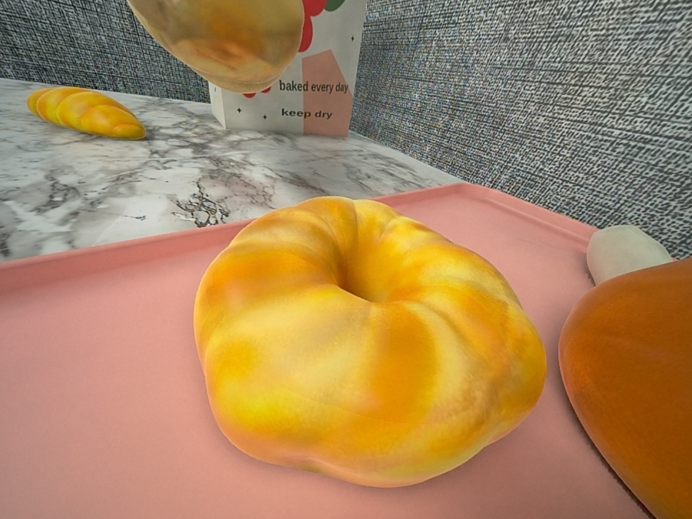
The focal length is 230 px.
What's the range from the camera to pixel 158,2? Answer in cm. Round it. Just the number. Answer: 8
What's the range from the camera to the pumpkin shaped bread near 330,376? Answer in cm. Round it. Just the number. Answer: 4
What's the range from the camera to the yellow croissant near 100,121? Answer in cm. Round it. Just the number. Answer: 20
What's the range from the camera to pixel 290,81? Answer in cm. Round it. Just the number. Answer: 32
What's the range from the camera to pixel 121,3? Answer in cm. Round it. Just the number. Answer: 40
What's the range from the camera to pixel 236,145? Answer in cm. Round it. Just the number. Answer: 27
